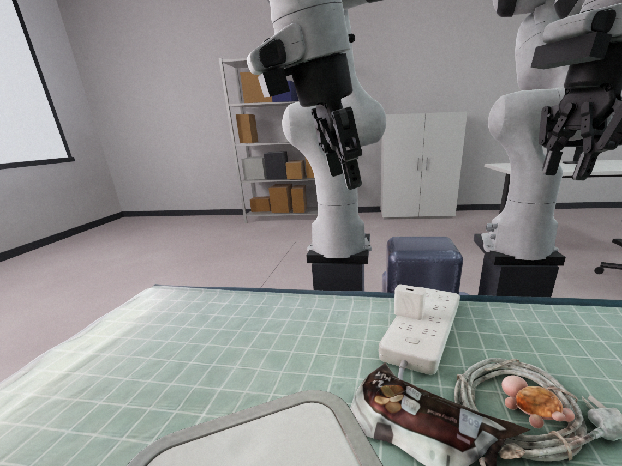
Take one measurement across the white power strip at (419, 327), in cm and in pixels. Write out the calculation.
Actual span ≈ 9.3 cm
Opposite edges: (393, 319), (447, 337)
Span in pixels = sqrt((447 - 393)^2 + (337 - 319)^2) = 57 px
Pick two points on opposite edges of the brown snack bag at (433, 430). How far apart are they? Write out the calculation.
Actual span ≈ 7.9 cm
Opposite edges: (419, 461), (448, 399)
Span in pixels = sqrt((448 - 419)^2 + (461 - 399)^2) = 68 px
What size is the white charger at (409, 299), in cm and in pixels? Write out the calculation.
Actual span ≈ 5.5 cm
Opposite edges: (408, 317), (410, 286)
Span in pixels = sqrt((410 - 408)^2 + (317 - 286)^2) = 31 px
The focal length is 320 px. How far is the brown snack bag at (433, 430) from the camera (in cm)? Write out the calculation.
Depth = focal length * actual span / span in pixels = 320 * 7.9 / 68 = 37.2 cm
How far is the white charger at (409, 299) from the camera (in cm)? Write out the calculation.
Depth = focal length * actual span / span in pixels = 320 * 5.5 / 31 = 56.8 cm
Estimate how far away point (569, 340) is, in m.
0.538
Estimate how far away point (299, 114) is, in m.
0.748
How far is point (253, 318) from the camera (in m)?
0.636
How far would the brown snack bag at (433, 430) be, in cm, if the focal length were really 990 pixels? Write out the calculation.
Depth = focal length * actual span / span in pixels = 990 * 7.9 / 68 = 115.0 cm
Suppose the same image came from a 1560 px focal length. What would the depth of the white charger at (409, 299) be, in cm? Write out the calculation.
Depth = focal length * actual span / span in pixels = 1560 * 5.5 / 31 = 276.8 cm
